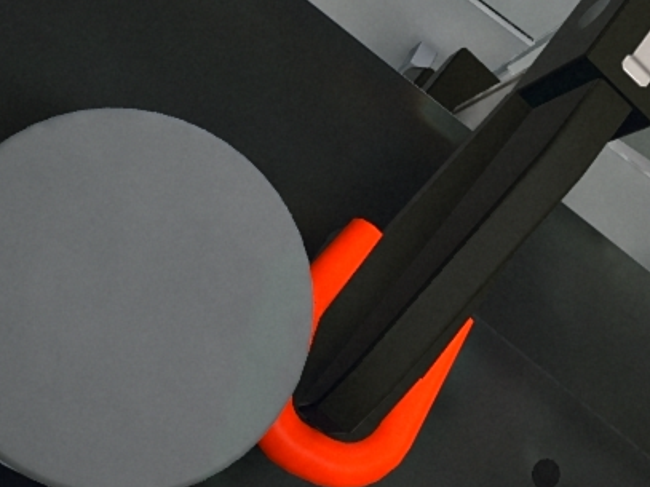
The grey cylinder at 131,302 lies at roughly 121 mm from the camera.
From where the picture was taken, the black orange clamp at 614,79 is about 166 mm away.
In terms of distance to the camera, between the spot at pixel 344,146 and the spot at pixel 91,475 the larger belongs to the spot at pixel 344,146.
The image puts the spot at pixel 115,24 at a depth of 193 mm.
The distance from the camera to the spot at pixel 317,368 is 173 mm.
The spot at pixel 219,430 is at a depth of 123 mm.
